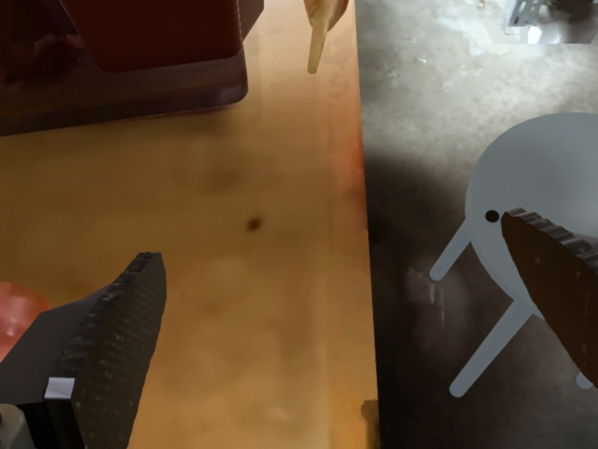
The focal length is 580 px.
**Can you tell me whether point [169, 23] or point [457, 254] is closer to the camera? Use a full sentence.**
For point [169, 23] versus point [457, 254], closer to the camera is point [169, 23].

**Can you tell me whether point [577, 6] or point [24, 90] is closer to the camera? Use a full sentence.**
For point [577, 6] versus point [24, 90], closer to the camera is point [24, 90].

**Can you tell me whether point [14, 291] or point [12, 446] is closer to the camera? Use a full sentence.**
For point [14, 291] versus point [12, 446], closer to the camera is point [12, 446].

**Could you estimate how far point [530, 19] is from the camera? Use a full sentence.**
Point [530, 19] appears at a camera distance of 132.3 centimetres.

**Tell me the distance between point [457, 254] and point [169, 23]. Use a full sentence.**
Going straight from point [457, 254] to point [169, 23] covers 75.2 centimetres.

